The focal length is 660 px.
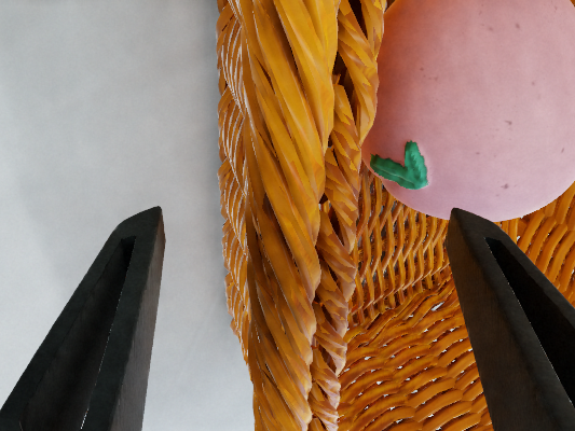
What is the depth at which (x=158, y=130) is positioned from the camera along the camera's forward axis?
0.174 m

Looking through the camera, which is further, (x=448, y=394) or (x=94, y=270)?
(x=448, y=394)

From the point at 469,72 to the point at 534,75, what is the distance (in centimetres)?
1.5

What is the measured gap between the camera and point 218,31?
0.163 meters

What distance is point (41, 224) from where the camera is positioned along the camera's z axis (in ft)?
0.552

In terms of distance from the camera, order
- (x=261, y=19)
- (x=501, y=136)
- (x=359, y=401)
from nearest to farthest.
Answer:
(x=261, y=19), (x=501, y=136), (x=359, y=401)

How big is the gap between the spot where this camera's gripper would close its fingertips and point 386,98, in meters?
0.048

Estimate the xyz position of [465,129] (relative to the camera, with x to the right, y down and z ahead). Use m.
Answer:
(0.041, -0.020, 0.151)

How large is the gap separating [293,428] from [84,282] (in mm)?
50

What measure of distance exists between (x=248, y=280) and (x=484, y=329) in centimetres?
4.0

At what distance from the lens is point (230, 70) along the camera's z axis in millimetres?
157

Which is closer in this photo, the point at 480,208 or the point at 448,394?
the point at 480,208

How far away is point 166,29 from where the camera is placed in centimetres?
15.9

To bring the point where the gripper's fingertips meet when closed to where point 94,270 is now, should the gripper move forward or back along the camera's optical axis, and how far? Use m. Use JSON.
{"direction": "back", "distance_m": 0.021}

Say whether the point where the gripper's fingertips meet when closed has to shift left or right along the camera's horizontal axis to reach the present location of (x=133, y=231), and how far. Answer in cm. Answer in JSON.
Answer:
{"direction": "left", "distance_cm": 3.1}

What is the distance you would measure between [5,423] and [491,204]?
0.124 metres

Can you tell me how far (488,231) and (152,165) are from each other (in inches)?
3.76

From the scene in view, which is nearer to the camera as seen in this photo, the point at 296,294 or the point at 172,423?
the point at 296,294

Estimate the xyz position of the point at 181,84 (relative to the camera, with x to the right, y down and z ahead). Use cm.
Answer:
(-2.7, -3.4, 17.0)

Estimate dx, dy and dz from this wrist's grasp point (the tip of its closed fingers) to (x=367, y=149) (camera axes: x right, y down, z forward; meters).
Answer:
(0.017, -0.021, 0.044)

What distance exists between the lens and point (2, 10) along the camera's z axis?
135mm

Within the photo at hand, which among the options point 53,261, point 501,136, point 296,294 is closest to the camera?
point 296,294

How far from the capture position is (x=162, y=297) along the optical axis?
20.8 centimetres

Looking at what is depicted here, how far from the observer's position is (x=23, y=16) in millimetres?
138

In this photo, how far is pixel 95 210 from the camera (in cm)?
17.6

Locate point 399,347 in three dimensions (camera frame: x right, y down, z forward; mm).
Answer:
(44, 51, 256)
